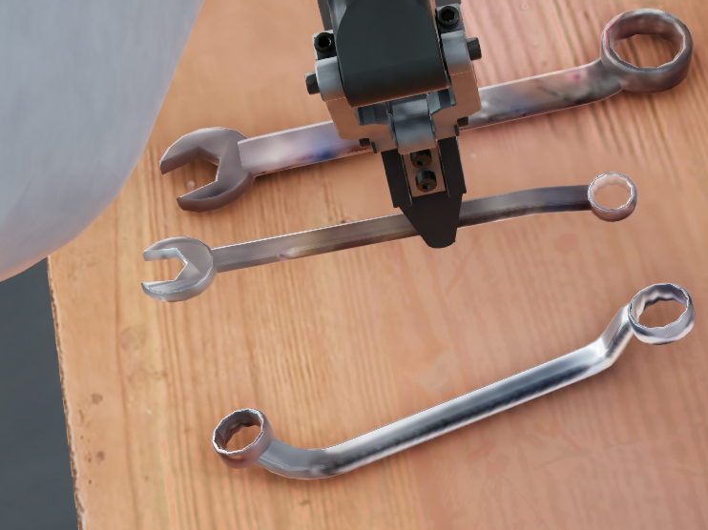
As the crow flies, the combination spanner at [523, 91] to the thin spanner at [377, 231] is 10.8 centimeters.
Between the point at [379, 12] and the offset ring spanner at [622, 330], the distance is 16.6 centimeters.
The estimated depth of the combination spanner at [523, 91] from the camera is 83.5 centimeters.
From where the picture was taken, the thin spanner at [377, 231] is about 74.7 centimeters away.
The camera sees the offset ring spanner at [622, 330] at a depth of 76.1 centimeters.
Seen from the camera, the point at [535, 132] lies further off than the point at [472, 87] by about 17.6 centimeters.
